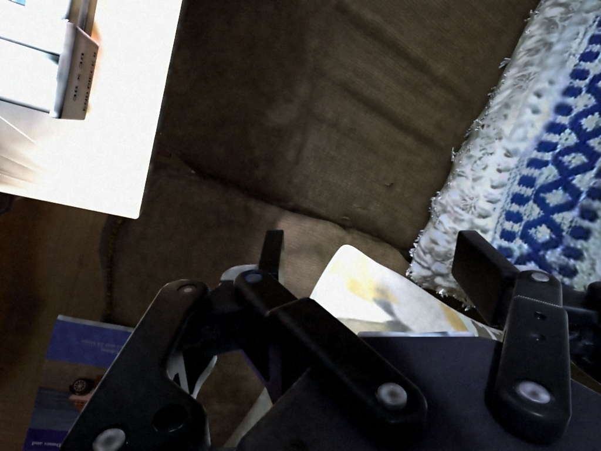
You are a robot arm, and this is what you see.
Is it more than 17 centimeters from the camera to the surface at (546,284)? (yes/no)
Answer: no
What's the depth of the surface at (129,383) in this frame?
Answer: ~7.6 centimeters
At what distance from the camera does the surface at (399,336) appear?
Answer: ~9.3 centimeters
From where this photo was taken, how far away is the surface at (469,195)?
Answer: ~48.8 centimeters
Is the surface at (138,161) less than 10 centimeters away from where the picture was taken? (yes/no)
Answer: no
